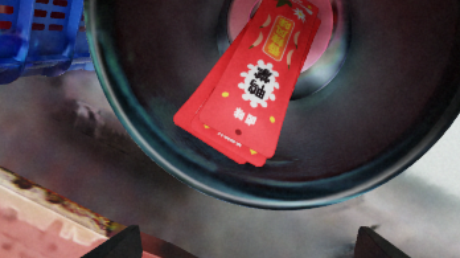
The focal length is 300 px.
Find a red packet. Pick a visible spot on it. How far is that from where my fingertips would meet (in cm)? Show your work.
Where the fingertips would meet: pixel (247, 239), depth ≈ 10.9 cm
Red packet: pixel (266, 62), depth ≈ 28.8 cm
Ahead = object depth - fingertip depth = 28.8 - 10.9 = 17.9 cm
Right of the fingertips ≈ 1.6 cm
Down from the fingertips ≈ -9.8 cm
Total distance = √(ahead² + right² + down²) = √(17.9² + 1.6² + (-9.8)²) = 20.5 cm
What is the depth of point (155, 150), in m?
0.22
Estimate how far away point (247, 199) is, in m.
0.22
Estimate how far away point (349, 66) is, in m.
0.41
